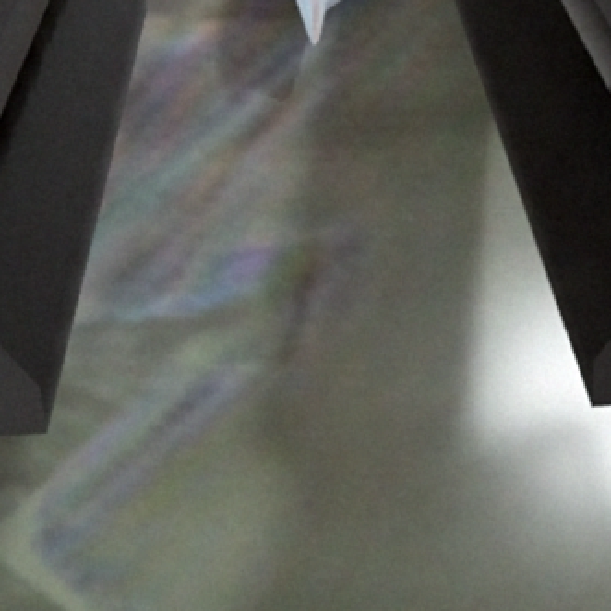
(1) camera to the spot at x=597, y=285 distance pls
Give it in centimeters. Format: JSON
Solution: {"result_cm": 7.7}
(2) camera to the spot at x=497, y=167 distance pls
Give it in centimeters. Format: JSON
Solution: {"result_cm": 15.7}
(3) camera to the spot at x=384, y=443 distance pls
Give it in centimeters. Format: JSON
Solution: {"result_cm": 15.2}
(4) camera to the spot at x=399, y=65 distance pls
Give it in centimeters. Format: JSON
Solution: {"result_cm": 15.9}
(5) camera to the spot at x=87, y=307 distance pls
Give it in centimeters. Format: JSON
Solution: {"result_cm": 15.5}
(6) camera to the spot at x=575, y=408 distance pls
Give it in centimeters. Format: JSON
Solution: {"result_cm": 15.2}
